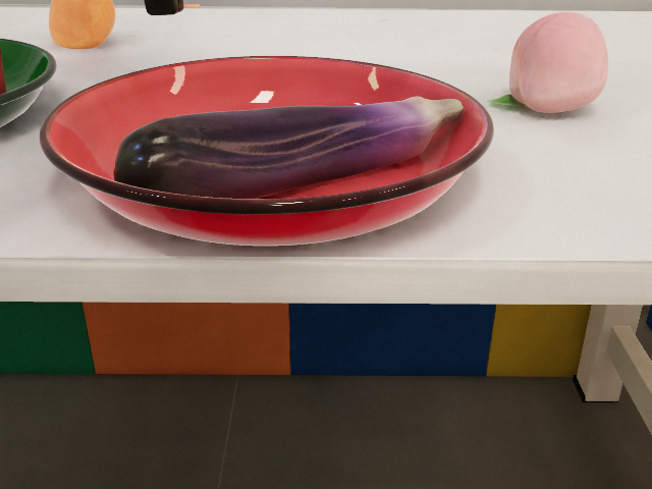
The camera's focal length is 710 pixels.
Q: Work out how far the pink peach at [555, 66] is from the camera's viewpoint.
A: 0.480 meters
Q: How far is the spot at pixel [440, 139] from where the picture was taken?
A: 0.434 meters
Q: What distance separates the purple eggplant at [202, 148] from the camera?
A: 0.343 meters
